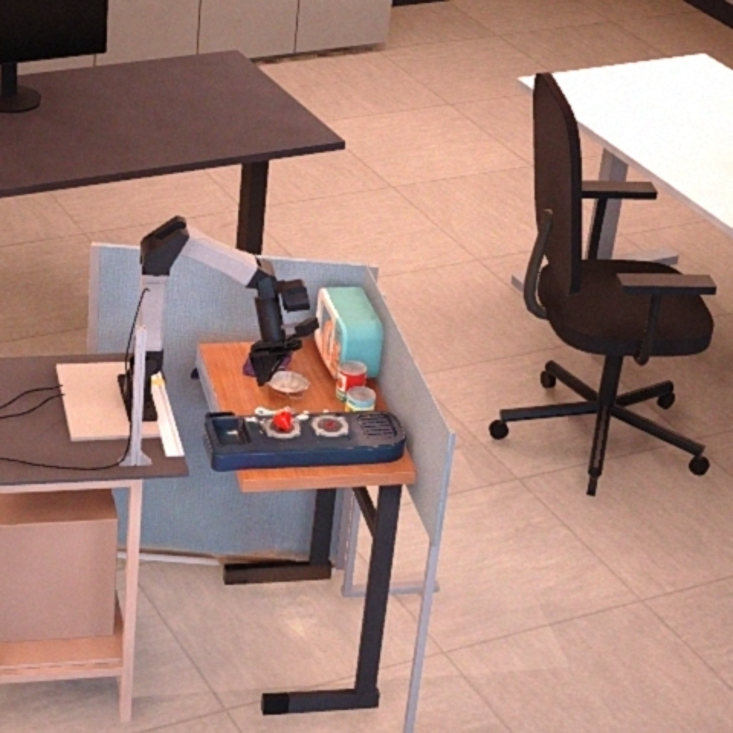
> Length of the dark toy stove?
I'd say 1.5 ft.
